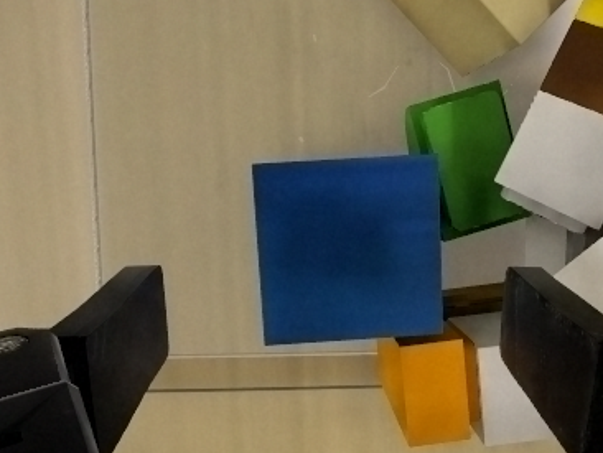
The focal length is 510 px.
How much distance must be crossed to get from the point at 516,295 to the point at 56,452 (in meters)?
0.09

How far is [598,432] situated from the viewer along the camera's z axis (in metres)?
0.07

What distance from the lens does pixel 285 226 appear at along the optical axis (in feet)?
0.47

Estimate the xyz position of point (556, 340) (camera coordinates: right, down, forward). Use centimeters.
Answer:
(4.2, 1.9, 8.3)

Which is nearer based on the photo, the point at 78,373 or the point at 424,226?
the point at 78,373

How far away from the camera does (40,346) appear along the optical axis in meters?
0.07

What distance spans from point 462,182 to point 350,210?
0.161ft

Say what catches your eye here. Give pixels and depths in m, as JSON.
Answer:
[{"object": "blue block", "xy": [358, 218], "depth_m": 0.143}, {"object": "orange brick", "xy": [445, 386], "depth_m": 0.152}]

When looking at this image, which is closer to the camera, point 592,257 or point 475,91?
point 592,257

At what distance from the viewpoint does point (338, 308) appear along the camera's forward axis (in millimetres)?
146

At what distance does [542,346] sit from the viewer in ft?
0.29

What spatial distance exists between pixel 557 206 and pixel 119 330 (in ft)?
0.40

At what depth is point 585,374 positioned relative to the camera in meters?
0.07

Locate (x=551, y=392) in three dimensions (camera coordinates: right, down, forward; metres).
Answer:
(0.043, 0.028, 0.085)

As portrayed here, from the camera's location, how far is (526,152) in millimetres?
147

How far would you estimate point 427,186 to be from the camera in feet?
0.47

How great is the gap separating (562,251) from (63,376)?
155 mm
